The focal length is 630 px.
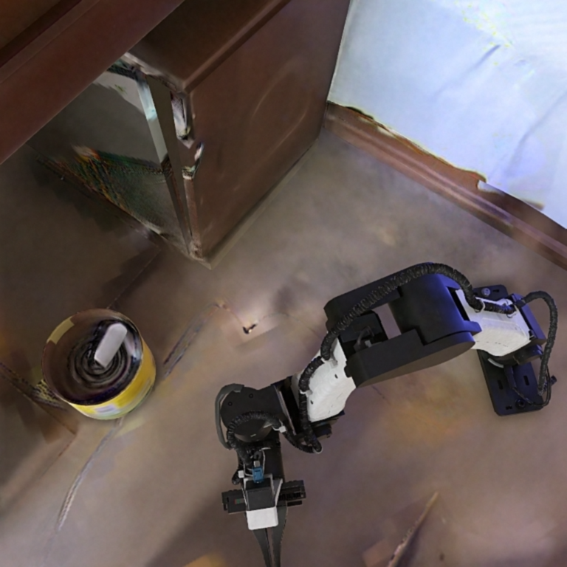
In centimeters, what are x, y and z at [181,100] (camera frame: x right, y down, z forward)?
(-9.8, -17.7, 61.1)

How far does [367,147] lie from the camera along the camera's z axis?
1090 millimetres

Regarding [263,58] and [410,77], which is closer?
[263,58]

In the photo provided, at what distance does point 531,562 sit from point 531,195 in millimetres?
503

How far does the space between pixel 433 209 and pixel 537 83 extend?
341 millimetres

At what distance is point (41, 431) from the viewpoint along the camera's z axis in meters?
0.918

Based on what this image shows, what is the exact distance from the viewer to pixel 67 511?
873 mm

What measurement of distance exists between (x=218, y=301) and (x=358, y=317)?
389 millimetres

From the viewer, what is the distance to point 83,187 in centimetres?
108.7

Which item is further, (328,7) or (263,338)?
(263,338)

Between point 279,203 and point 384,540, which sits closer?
point 384,540

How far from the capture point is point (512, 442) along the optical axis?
2.988 feet

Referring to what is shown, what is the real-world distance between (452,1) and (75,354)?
66.8 centimetres

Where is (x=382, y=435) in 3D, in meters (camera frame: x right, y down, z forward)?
(0.143, 0.221, 0.915)

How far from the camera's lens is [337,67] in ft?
3.032

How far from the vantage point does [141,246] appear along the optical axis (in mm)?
1041

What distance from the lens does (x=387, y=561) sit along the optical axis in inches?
33.36
